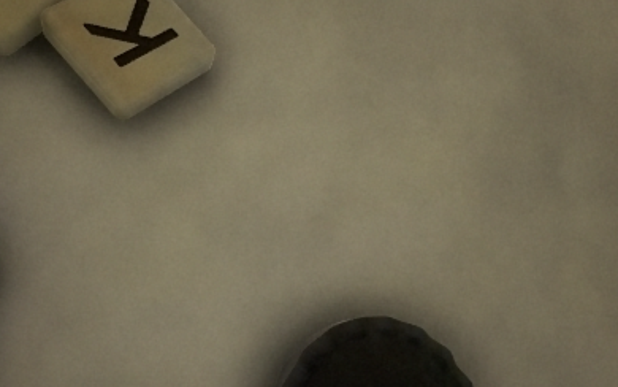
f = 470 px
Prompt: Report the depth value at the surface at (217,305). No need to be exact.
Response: 7 cm.

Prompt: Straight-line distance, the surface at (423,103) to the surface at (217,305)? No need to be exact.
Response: 6 cm.

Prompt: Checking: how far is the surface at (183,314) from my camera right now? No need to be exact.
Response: 7 cm.

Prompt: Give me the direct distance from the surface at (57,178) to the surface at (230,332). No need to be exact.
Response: 3 cm.

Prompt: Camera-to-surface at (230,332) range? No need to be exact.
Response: 7 cm.

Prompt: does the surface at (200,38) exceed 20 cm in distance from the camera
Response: No.

